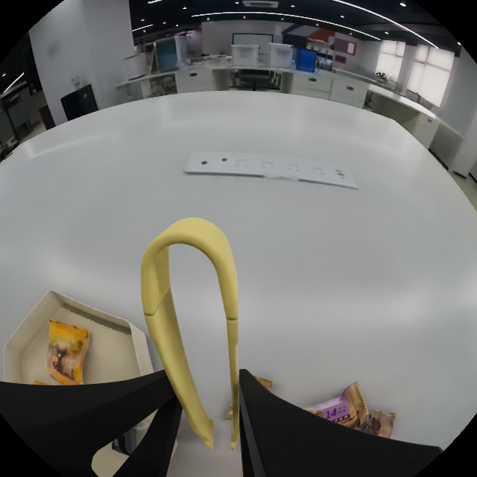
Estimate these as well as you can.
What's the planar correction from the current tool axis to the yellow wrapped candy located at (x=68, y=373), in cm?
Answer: 13.9 cm left, 5.9 cm down.
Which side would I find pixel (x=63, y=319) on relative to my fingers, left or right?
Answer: Left.
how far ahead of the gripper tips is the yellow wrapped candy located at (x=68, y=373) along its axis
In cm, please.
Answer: ~4.0 cm.
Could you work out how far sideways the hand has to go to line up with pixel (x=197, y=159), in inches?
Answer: 2.4 in left.
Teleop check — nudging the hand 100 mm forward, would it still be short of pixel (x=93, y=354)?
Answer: No.
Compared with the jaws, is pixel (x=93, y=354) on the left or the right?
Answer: Left.
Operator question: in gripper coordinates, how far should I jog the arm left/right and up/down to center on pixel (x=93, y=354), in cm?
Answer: 13.0 cm left, 5.1 cm down.
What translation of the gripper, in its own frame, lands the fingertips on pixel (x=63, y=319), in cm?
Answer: 18.6 cm left, 2.8 cm down, 8.9 cm forward.
